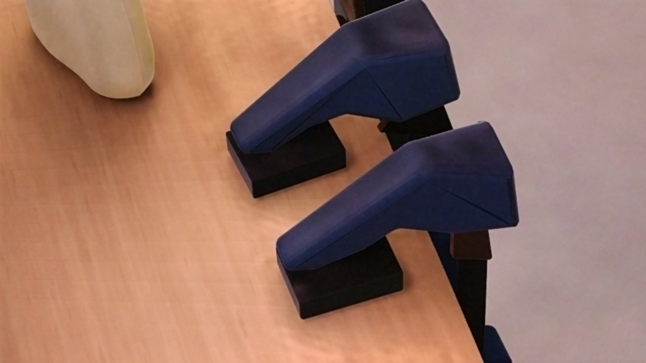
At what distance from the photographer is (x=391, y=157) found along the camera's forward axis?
56.4 cm

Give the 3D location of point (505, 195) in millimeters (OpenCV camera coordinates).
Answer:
(53, 4, 565)

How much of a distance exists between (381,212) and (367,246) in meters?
0.016

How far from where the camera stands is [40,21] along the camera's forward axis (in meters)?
0.647

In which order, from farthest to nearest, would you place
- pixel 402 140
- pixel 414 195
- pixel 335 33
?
1. pixel 402 140
2. pixel 335 33
3. pixel 414 195

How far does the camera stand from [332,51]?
1.955 feet

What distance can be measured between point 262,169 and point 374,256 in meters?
0.050

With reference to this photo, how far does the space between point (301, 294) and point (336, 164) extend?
5.8 cm

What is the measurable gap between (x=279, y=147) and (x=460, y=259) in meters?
0.067

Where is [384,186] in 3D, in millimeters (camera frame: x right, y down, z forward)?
(18, 2, 561)

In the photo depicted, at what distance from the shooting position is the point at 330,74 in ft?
1.946

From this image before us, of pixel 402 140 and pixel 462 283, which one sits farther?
pixel 402 140

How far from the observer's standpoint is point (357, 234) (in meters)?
0.567

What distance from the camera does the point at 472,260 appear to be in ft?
1.974

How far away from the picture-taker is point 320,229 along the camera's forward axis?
56.8cm

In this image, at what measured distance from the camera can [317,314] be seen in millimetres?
576

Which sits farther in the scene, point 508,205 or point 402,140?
point 402,140
